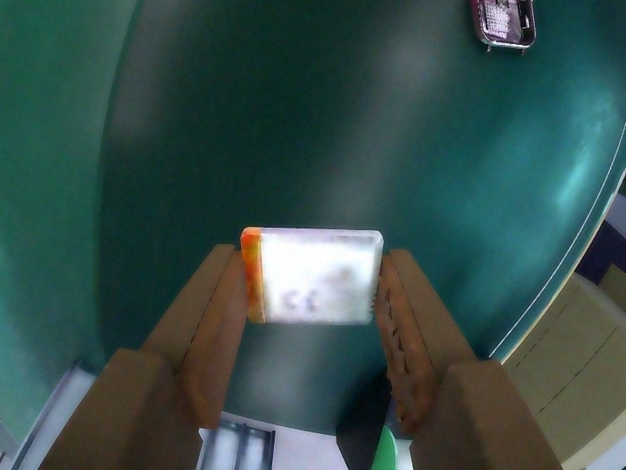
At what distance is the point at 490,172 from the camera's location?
0.155 metres

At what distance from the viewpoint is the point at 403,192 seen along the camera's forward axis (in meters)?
0.161

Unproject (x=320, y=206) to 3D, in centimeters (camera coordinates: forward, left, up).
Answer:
(16.5, -0.4, 1.5)

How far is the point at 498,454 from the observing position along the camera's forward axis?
0.81 inches

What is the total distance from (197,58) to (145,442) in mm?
157

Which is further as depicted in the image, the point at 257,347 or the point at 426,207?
the point at 257,347

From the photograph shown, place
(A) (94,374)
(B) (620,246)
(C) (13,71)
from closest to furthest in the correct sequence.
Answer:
(C) (13,71) < (A) (94,374) < (B) (620,246)

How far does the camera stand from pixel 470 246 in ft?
0.573

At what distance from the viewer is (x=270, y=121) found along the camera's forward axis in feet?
0.479

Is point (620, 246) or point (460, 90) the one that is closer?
point (460, 90)

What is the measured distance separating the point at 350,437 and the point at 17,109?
348mm

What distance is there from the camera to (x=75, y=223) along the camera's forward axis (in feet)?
0.559

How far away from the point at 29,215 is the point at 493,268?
1.073ft

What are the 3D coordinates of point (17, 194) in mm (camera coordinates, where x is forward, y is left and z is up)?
(161, 217, 30)

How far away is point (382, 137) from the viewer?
149mm

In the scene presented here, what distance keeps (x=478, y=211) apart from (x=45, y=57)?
0.278 m

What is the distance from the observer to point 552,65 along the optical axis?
0.125 meters

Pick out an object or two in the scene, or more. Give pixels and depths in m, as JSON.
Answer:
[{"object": "battery", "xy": [313, 259], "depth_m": 0.060}]
